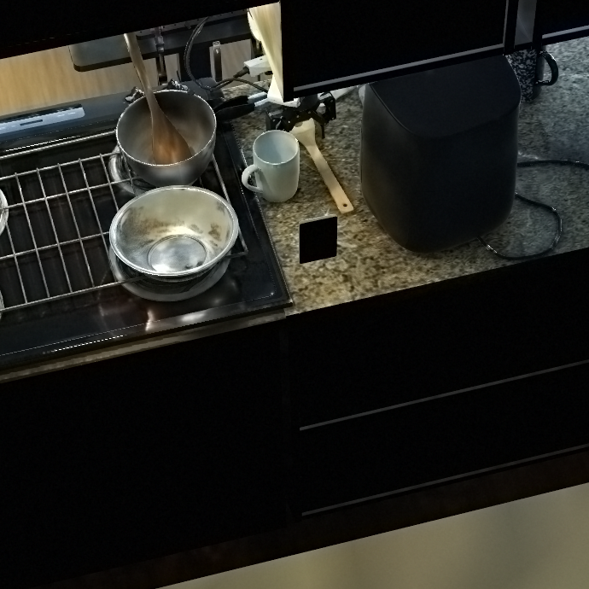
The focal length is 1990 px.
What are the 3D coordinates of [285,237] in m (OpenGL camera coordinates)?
(-0.018, 0.111, -3.897)

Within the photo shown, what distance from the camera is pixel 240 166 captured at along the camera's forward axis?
13.087 ft

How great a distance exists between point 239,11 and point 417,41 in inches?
43.11

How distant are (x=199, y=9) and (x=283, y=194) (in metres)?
0.874

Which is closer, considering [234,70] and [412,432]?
[412,432]

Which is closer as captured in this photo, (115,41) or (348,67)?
(348,67)

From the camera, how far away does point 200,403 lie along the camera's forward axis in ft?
13.107

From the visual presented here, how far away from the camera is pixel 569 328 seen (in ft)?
13.415

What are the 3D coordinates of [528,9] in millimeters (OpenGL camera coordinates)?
(392, 477, -3341)

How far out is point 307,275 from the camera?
3.840 meters

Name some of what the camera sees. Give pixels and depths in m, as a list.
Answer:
- light wooden spatula (334, 189): 3.960 m
- white mug (278, 151): 3.948 m
- shallow steel bowl (178, 232): 3.855 m

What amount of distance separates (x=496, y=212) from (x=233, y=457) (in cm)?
80.1

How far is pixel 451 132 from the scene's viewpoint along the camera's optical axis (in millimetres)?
3596

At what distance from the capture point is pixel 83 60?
13.984ft

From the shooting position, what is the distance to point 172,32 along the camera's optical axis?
169.36 inches

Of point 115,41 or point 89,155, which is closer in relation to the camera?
point 89,155

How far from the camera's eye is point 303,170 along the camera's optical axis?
13.131ft
